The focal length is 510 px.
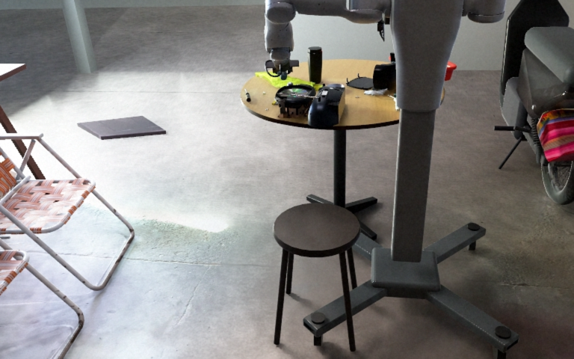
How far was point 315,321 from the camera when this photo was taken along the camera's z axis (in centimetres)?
194.2

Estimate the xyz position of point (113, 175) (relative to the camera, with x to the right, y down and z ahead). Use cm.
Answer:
(-114.7, -2.7, 338.5)

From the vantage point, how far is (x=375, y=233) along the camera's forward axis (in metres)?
2.62

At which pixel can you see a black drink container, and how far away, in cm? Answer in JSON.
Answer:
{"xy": [315, 69], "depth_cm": 247.2}

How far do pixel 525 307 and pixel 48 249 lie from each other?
2.05 metres

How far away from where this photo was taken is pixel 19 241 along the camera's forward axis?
108.10 inches

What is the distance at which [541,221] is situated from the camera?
269.4 centimetres

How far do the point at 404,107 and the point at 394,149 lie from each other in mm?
1774

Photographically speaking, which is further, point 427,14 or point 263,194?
point 263,194

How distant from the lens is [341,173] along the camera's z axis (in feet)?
8.68

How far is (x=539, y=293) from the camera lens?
87.31 inches

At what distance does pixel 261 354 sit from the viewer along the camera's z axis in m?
1.99

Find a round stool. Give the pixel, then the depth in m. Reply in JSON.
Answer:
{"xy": [318, 231], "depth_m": 1.876}

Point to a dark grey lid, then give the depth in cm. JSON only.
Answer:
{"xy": [358, 81], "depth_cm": 248.8}

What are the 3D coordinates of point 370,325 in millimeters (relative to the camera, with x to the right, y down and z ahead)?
(340, 597, 2096)

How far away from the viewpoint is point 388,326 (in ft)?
6.85

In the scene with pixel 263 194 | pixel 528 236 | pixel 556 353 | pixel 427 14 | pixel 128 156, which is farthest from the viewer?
pixel 128 156

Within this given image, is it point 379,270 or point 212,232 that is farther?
point 212,232

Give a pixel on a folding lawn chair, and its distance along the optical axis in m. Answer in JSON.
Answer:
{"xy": [11, 201], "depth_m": 2.445}

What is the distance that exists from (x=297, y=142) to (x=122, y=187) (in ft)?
4.11

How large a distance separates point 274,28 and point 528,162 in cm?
221.3
